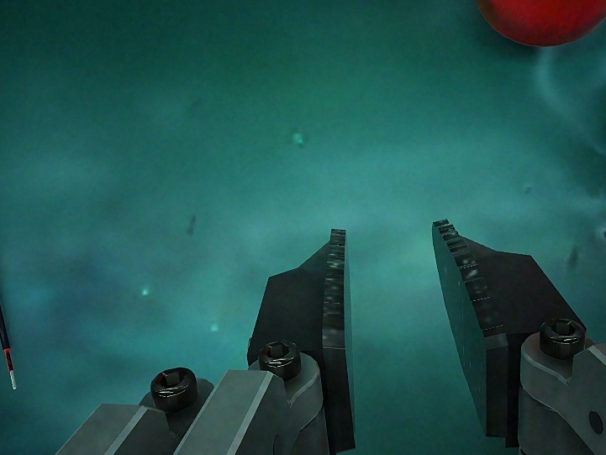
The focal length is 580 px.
depth gap the point at column 445, row 260 vs the point at column 491, row 356 ... 3.3 centimeters
the point at column 510, row 404 z distance from camera ... 8.3 centimeters
farther object (the point at column 276, row 393 | the point at column 492, row 286) ... The point at column 492, row 286
estimated depth of the point at column 594, row 363 ... 5.9 centimeters
lens-to-point at column 277, row 446 distance ... 6.4 centimeters
point-to-point distance the point at column 510, row 404–the point at column 445, row 260 ... 3.6 centimeters
